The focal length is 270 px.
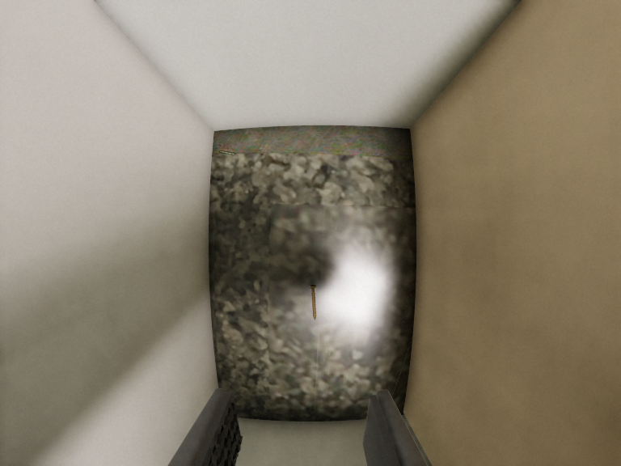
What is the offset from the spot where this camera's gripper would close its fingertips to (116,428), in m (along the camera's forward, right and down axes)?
(0.005, -0.088, 0.029)

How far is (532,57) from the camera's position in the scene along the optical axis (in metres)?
0.067

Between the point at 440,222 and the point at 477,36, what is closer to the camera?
the point at 477,36

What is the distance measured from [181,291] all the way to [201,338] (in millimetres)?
53

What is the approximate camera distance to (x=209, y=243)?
0.736 ft

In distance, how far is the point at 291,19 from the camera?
97 millimetres

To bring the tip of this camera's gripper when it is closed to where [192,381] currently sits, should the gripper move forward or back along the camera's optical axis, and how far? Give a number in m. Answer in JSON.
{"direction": "forward", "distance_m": 0.095}

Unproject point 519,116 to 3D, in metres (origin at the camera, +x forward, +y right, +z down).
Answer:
(0.086, 0.092, -0.051)

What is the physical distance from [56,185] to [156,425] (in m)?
0.138

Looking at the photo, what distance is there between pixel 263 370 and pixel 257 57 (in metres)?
0.241

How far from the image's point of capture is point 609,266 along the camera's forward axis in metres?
0.046

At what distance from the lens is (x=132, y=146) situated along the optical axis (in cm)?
11.2

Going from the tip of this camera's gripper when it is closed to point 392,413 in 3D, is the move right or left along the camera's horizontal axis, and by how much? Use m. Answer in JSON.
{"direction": "right", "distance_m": 0.026}

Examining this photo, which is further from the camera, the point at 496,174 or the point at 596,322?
the point at 496,174

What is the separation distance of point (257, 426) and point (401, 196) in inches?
9.87

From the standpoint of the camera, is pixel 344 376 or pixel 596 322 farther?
pixel 344 376

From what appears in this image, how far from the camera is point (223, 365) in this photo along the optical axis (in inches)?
8.71

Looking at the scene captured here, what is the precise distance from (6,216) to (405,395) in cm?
30.2

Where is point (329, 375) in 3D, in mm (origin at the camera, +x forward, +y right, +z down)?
(220, 17, 129)

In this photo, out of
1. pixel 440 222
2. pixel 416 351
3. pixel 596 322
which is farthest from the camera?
pixel 416 351

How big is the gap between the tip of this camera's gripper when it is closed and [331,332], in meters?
0.150

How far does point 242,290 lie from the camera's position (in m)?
0.223

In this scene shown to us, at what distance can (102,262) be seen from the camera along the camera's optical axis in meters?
0.093

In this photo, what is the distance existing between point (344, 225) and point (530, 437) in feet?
0.645

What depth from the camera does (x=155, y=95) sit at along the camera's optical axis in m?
0.126

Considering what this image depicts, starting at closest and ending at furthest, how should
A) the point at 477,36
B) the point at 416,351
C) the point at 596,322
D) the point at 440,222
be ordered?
the point at 596,322 < the point at 477,36 < the point at 440,222 < the point at 416,351

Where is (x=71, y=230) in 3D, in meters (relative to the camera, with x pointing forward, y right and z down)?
(0.075, -0.091, -0.001)
